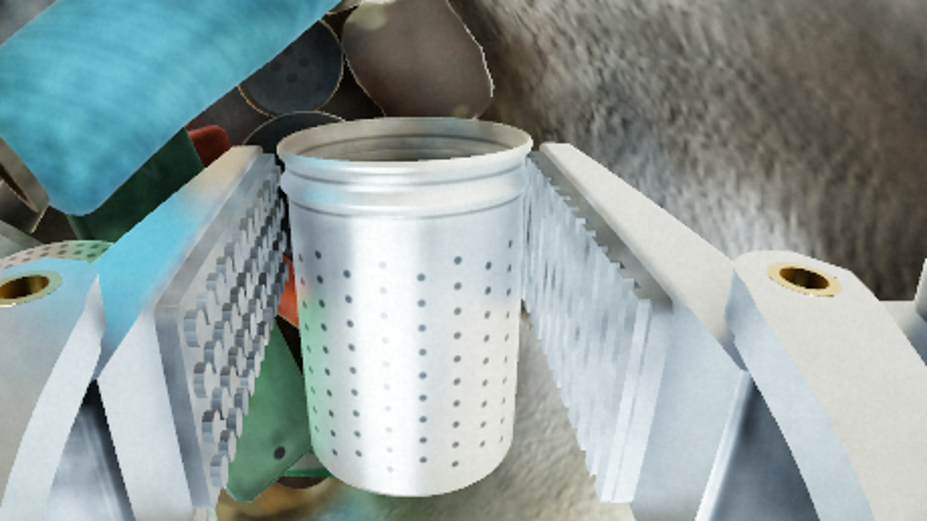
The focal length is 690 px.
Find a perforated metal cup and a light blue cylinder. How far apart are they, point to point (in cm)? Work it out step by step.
Perforated metal cup: at (427, 396), depth ≈ 9.8 cm
Light blue cylinder: at (178, 17), depth ≈ 7.4 cm
Difference in the image plane ≈ 5.6 cm
Depth difference = 9.8 − 7.4 = 2.4 cm
Total distance = √(difference in the image plane² + depth difference²) = √(5.6² + 2.4²) = 6.1 cm
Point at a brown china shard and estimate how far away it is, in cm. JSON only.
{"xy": [396, 59], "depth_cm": 11.4}
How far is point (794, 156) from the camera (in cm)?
6.9
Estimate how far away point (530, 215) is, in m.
0.10
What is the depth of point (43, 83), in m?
0.07
